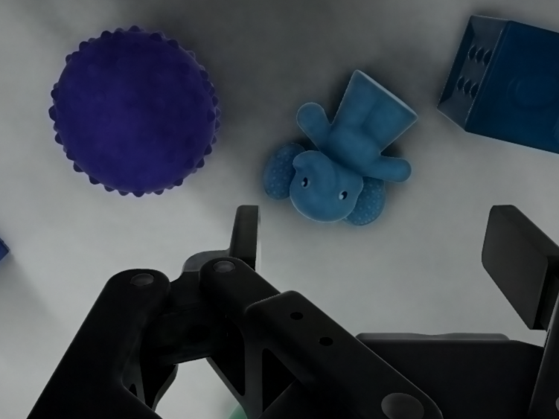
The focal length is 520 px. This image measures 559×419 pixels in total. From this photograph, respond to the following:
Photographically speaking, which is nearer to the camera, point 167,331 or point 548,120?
point 167,331

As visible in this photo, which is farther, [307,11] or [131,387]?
[307,11]

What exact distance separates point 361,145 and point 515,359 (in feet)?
0.684

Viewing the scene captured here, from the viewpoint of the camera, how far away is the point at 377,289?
363 mm

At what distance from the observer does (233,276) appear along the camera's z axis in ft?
0.377

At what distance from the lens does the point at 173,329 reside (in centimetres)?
11.5

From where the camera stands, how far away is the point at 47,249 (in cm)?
34.8

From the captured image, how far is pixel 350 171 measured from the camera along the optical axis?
0.304 metres

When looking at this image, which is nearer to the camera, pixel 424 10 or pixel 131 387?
pixel 131 387

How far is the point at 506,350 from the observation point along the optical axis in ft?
0.315

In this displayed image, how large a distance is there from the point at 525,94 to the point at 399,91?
0.073 m

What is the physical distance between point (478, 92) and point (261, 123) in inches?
4.83

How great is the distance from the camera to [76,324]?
1.220 ft

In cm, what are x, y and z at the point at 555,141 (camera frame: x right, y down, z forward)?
(14.0, -3.5, 26.9)

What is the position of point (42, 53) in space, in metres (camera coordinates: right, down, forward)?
(-0.138, -0.091, 0.299)

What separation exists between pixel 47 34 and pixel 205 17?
91 mm

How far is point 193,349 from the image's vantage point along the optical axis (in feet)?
0.390
